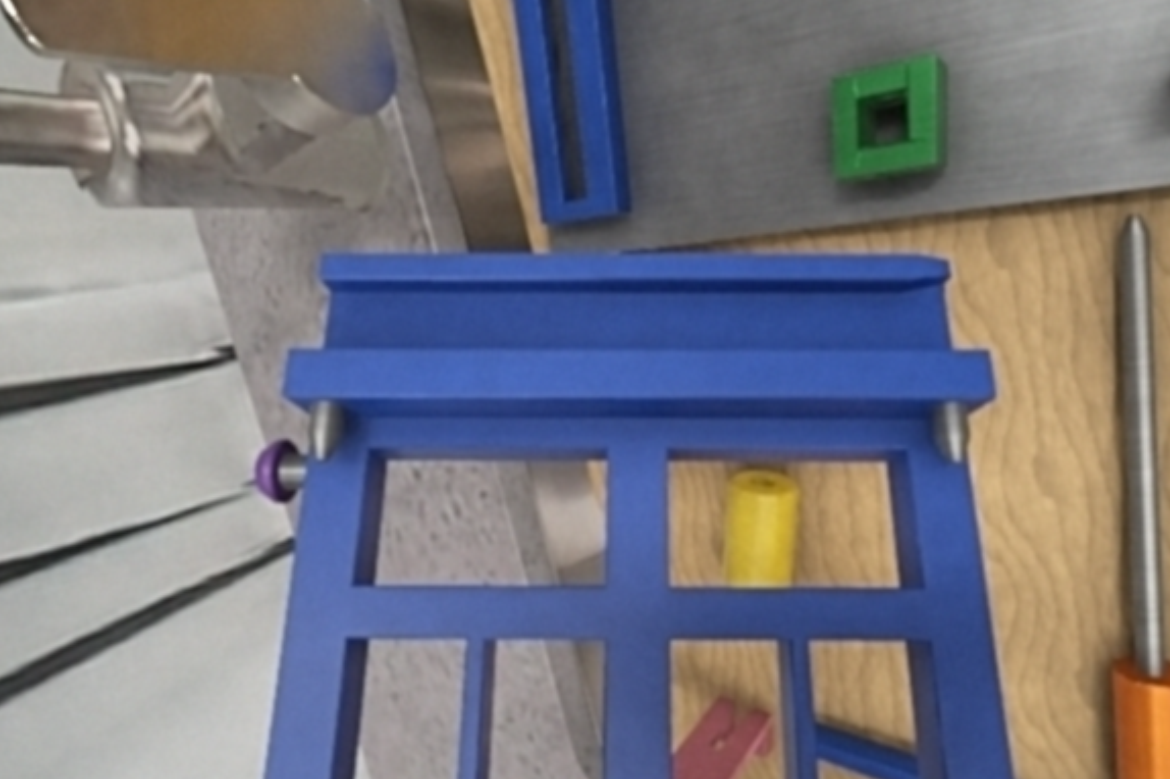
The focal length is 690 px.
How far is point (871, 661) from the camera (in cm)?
23.0
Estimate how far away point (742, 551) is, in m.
0.222
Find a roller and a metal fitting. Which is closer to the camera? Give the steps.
Roller: at (757, 529), depth ≈ 21.7 cm
Metal fitting: at (300, 72), depth ≈ 18.9 cm
Comparison: 18.9 < 21.7
Closer: metal fitting
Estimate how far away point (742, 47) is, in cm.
19.7
